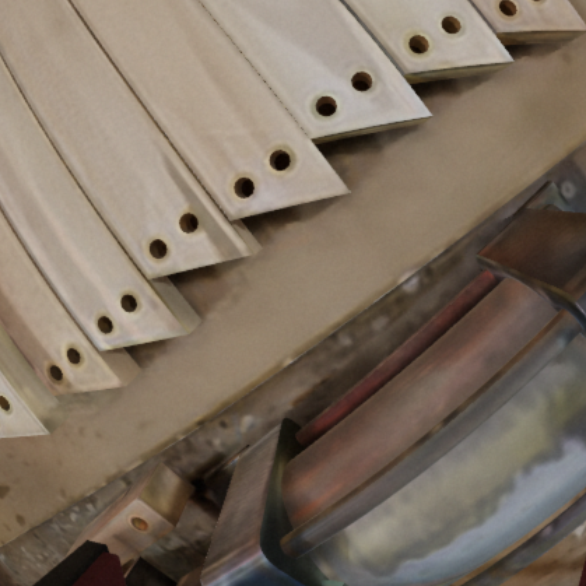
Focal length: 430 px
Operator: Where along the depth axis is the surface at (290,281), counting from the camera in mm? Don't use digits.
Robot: One hundred ninety-two millimetres
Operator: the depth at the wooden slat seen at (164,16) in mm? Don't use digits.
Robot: One hundred fifty-one millimetres
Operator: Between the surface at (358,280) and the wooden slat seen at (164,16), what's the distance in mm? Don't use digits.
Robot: One hundred forty-four millimetres
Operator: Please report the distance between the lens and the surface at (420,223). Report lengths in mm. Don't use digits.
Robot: One hundred eighty-one millimetres
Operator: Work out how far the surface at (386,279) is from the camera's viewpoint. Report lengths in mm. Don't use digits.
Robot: One hundred eighty-eight millimetres
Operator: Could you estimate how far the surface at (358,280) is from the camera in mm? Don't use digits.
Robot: One hundred eighty-nine millimetres
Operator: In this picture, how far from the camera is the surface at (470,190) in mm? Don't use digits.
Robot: One hundred seventy-five millimetres
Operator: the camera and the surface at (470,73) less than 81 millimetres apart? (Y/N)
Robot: N
